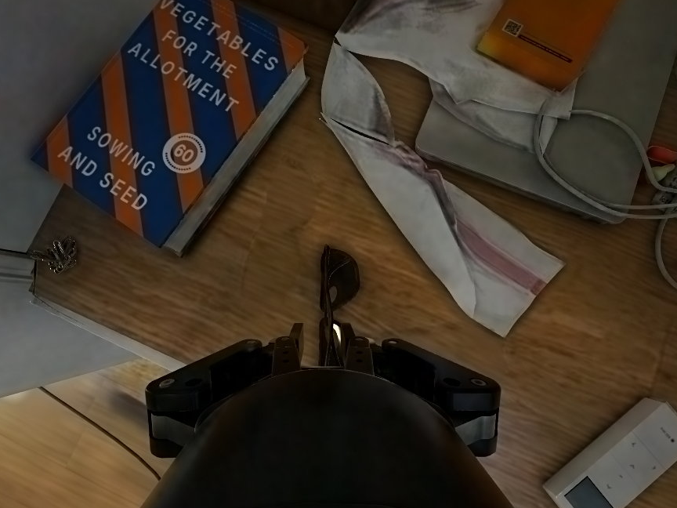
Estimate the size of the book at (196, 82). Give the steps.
Real size ≈ 23.4 cm
Endpoints: (104, 210), (249, 10)
Size in the image = √((249 − 104)² + (210 − 10)²) = 247 px
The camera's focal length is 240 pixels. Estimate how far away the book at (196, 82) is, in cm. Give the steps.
Depth = focal length × real size ÷ size in the image = 240 × 23.4 ÷ 247 = 22.7 cm
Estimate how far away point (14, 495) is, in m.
0.91
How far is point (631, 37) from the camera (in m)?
0.25
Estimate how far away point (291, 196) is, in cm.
25.1
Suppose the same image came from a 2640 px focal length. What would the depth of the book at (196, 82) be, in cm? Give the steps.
Depth = focal length × real size ÷ size in the image = 2640 × 23.4 ÷ 247 = 250.1 cm
